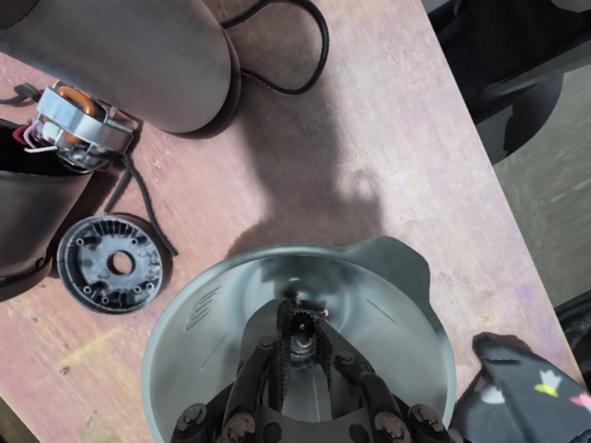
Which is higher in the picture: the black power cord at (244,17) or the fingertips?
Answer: The black power cord at (244,17) is higher in the picture.
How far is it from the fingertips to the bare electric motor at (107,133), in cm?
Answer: Roughly 22.5cm.
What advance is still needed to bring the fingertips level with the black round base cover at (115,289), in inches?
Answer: 2.2in in the pointing direction.
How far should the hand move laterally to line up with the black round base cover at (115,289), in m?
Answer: Looks like 0.201m to the left.
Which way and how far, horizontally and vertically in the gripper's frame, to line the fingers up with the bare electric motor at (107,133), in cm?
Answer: Move 16.4cm to the left and 15.4cm up.
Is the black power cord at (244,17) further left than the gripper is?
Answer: Yes.
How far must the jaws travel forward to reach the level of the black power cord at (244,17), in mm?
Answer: 13mm more.
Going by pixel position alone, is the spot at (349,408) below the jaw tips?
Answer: Yes.
